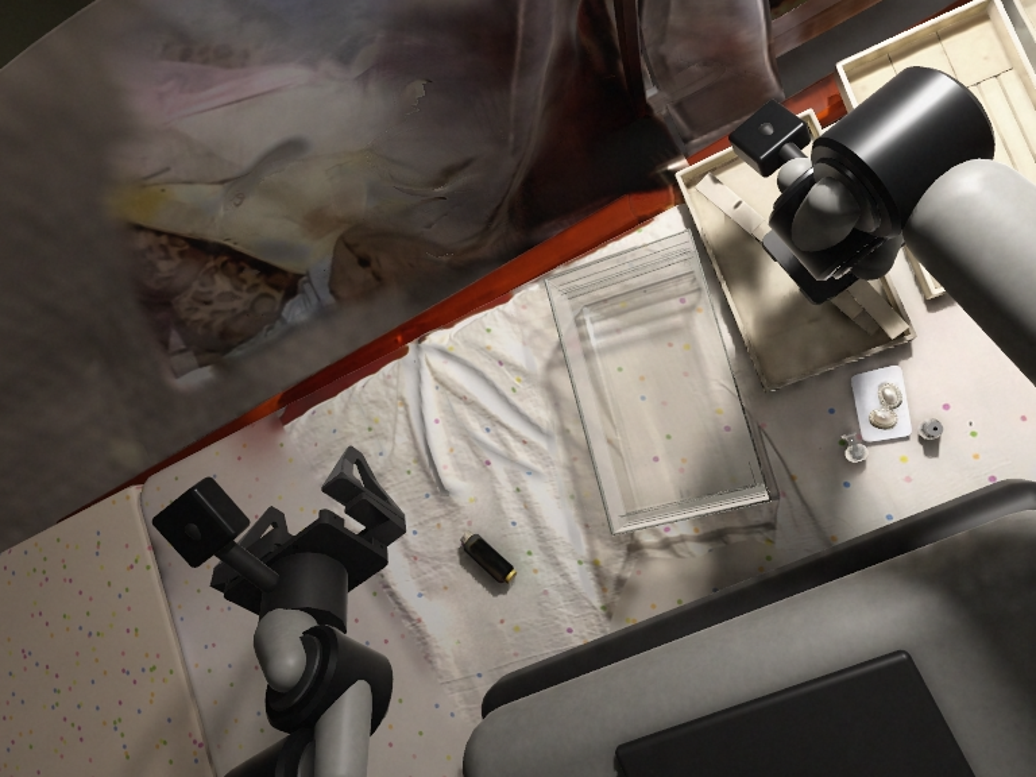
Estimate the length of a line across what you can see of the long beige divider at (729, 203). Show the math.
True span ~ 7.1 cm
Edge pixels: (701, 179), (757, 226)
Span in the image = sqrt((757 - 701)**2 + (226 - 179)**2) = 73 px
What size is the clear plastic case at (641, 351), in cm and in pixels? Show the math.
True span ~ 24.0 cm
Edge pixels: (612, 255), (691, 518)
Span in the image = sqrt((691 - 612)**2 + (518 - 255)**2) = 275 px
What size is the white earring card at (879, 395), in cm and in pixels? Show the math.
True span ~ 6.2 cm
Edge pixels: (875, 369), (887, 439)
Span in the image = sqrt((887 - 875)**2 + (439 - 369)**2) = 71 px
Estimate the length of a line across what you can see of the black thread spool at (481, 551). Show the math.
True span ~ 6.8 cm
Edge pixels: (464, 535), (512, 580)
Span in the image = sqrt((512 - 464)**2 + (580 - 535)**2) = 66 px
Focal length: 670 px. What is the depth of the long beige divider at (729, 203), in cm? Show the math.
Distance from the camera = focal length * true span / span in the image = 670 * 7.1 / 73 = 65.2 cm
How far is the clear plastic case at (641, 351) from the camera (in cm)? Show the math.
Distance from the camera = focal length * true span / span in the image = 670 * 24.0 / 275 = 58.5 cm
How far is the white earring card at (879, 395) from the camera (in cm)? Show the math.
Distance from the camera = focal length * true span / span in the image = 670 * 6.2 / 71 = 58.5 cm
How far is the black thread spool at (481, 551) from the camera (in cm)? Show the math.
Distance from the camera = focal length * true span / span in the image = 670 * 6.8 / 66 = 69.0 cm
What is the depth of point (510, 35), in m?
0.608
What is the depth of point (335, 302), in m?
1.238
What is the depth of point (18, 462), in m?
1.431
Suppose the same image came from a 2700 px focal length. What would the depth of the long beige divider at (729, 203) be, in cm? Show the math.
Distance from the camera = focal length * true span / span in the image = 2700 * 7.1 / 73 = 262.6 cm
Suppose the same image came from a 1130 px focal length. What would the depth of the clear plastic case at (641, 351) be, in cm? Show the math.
Distance from the camera = focal length * true span / span in the image = 1130 * 24.0 / 275 = 98.6 cm
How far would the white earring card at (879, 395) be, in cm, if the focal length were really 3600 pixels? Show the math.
Distance from the camera = focal length * true span / span in the image = 3600 * 6.2 / 71 = 314.4 cm
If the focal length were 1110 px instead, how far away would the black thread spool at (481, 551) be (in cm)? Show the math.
Distance from the camera = focal length * true span / span in the image = 1110 * 6.8 / 66 = 114.4 cm
